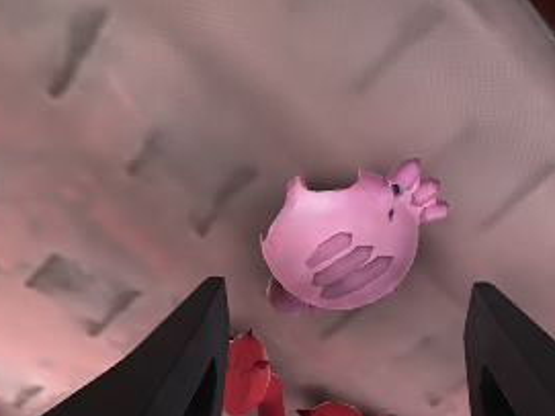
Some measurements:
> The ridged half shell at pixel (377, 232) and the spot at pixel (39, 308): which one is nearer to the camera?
Checking the ridged half shell at pixel (377, 232) against the spot at pixel (39, 308), the one with less depth is the ridged half shell at pixel (377, 232).
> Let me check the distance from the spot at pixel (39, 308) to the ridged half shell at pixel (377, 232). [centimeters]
The spot at pixel (39, 308) and the ridged half shell at pixel (377, 232) sit about 7.5 cm from each other.
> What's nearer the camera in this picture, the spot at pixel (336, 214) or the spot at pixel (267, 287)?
Checking the spot at pixel (336, 214) against the spot at pixel (267, 287), the one with less depth is the spot at pixel (336, 214).
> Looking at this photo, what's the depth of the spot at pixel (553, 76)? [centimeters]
The range from the camera to the spot at pixel (553, 76) is 10.4 cm.
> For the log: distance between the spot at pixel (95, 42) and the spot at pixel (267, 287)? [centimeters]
The spot at pixel (95, 42) and the spot at pixel (267, 287) are 5.6 cm apart.
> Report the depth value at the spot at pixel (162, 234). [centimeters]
In camera coordinates, the spot at pixel (162, 234) has a depth of 12.5 cm.
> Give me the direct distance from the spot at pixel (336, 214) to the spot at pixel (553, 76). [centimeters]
The spot at pixel (336, 214) and the spot at pixel (553, 76) are 4.1 cm apart.
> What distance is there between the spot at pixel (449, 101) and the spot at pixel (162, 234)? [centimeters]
Measured point to point, the spot at pixel (449, 101) and the spot at pixel (162, 234) are 5.7 cm apart.
